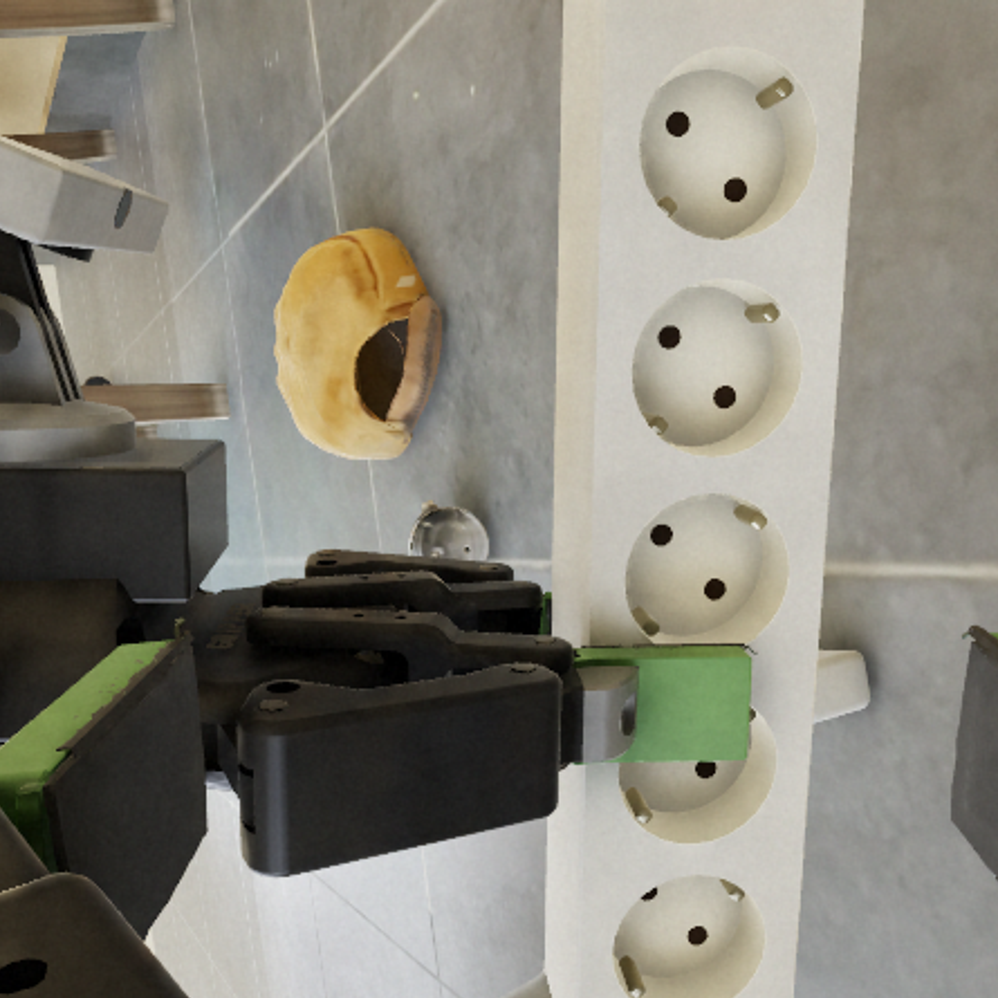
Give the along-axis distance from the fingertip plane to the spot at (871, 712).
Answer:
~31.6 cm
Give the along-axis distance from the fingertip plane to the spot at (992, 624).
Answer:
~26.8 cm
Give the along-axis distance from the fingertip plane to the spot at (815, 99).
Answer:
~9.8 cm
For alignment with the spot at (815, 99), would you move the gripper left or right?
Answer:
right
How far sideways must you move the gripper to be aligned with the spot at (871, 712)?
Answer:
right by 15.6 cm
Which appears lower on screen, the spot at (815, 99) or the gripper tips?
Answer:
the gripper tips
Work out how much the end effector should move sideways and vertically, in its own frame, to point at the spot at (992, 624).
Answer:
right by 18.3 cm, down by 8.6 cm
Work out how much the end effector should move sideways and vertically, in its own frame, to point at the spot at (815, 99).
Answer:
right by 5.2 cm, up by 8.2 cm
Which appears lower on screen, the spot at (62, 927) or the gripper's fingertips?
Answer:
the spot at (62, 927)
